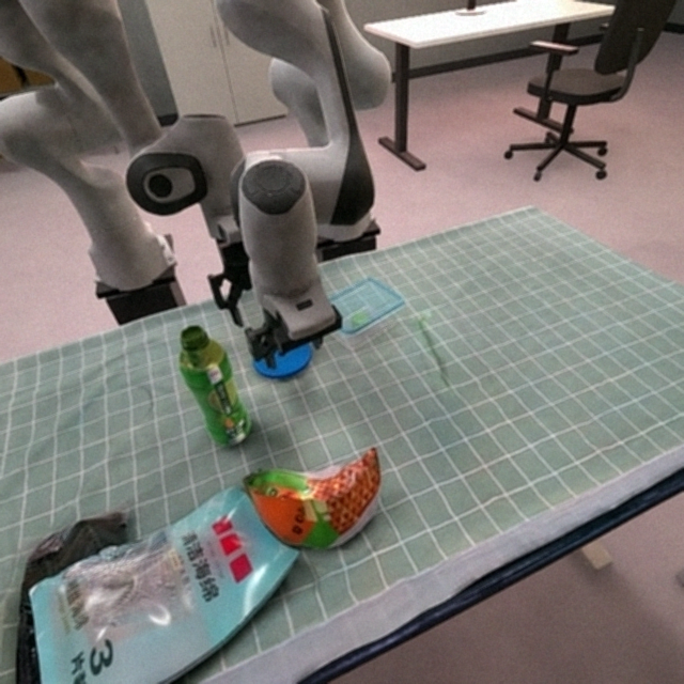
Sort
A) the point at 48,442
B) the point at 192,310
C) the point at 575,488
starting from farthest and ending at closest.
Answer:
the point at 192,310, the point at 48,442, the point at 575,488

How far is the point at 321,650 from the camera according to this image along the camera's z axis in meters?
0.492

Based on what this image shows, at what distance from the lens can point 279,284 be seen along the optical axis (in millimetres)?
554

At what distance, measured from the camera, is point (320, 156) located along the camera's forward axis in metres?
0.558

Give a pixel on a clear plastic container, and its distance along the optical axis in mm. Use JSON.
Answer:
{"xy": [386, 325], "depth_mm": 848}

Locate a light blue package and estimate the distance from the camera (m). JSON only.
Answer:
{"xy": [180, 590], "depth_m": 0.521}

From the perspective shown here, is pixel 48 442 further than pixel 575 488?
Yes

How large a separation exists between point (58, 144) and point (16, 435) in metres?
0.504

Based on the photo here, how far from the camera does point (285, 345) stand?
58.4cm

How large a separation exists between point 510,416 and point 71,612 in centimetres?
62.1

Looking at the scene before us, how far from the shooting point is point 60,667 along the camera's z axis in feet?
1.502

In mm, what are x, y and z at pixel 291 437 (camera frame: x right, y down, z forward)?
(-78, 148, 699)

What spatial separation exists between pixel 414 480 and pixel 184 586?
0.316m

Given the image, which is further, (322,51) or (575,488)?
(575,488)

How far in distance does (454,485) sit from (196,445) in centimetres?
39.1

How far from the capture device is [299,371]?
792 millimetres

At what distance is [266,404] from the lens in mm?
752

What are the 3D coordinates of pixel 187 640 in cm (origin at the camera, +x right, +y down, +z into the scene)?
(-16.6, 32.1, 48.7)

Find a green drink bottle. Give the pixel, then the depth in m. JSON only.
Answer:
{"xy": [227, 425], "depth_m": 0.662}

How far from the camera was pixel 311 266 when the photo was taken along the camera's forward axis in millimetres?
565
